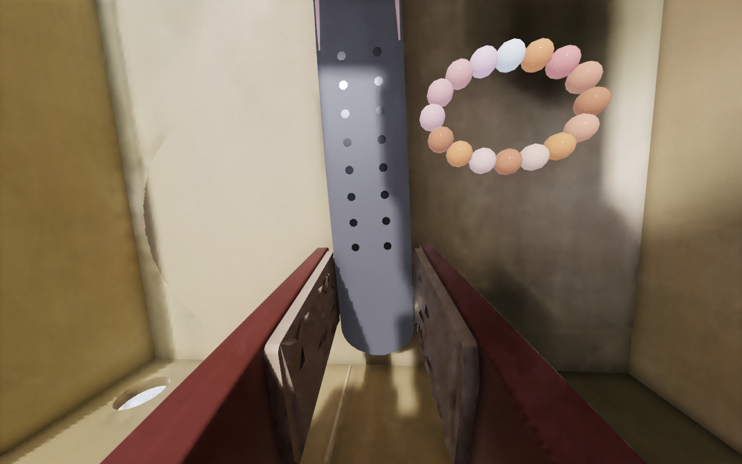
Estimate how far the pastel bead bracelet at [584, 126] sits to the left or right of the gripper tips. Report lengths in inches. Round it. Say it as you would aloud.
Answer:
three inches to the right
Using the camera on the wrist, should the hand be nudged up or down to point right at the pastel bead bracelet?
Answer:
up
